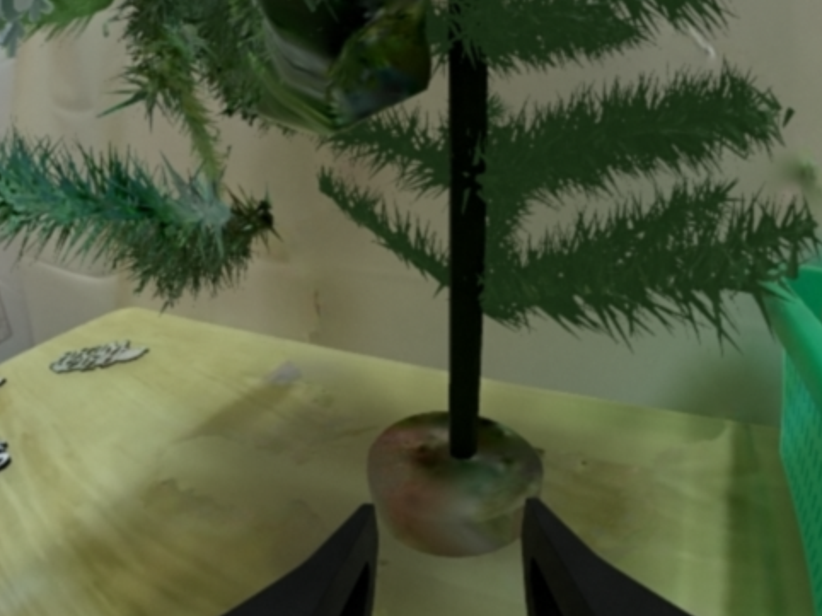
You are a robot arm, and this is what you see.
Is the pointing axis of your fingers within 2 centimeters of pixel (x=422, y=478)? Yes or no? no
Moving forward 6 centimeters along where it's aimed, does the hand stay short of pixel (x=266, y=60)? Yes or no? no
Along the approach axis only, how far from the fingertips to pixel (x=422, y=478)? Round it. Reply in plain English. Along the tool axis, pixel (x=422, y=478) sits beyond the tool tip by 2 inches.
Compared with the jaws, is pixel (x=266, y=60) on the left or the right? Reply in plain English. To bring the tool in line with pixel (x=266, y=60), nudge it left.
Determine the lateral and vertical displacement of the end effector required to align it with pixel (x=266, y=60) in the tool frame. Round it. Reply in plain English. Aligning the claw with pixel (x=266, y=60) in the gripper's frame takes 2 inches to the left and 4 inches up.
